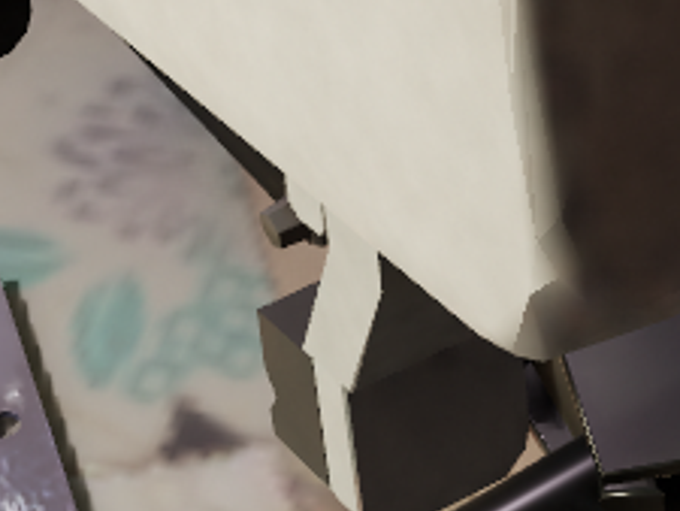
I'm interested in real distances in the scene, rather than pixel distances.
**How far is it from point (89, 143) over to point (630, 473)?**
12.6 cm

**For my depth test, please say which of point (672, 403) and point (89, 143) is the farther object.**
Point (89, 143)

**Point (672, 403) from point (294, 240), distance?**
7.2 cm

